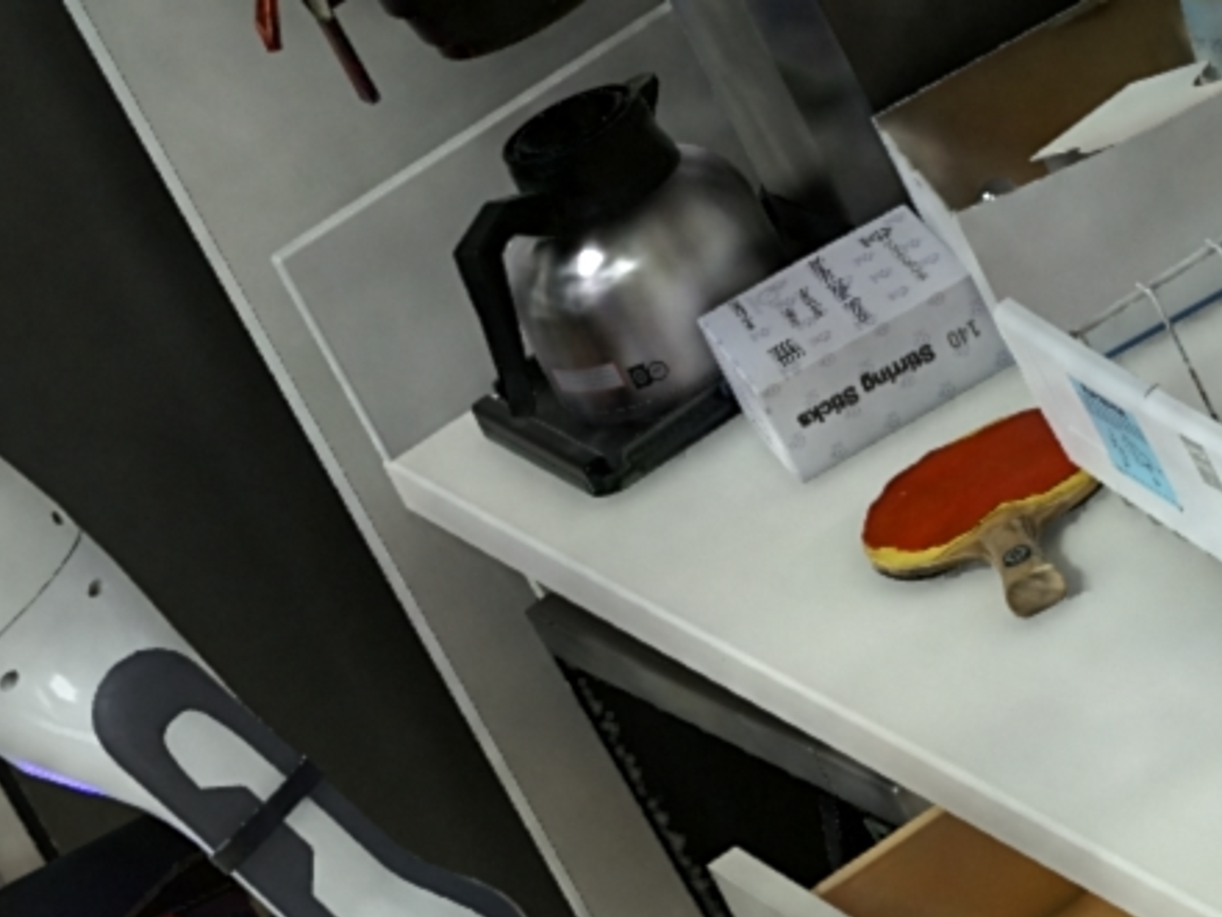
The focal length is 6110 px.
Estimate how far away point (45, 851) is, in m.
3.975
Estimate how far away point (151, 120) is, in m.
3.761
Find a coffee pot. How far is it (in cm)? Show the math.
Location: (584, 176)
Edge pixels: (480, 324), (752, 188)
Size in the image = √((752 − 480)² + (324 − 188)²) = 304 px
Physical size ≈ 18.8 cm
Distance from the camera = focal length × physical size / size in the image = 6110 × 18.8 / 304 = 377.9 cm
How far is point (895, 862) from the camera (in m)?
3.279
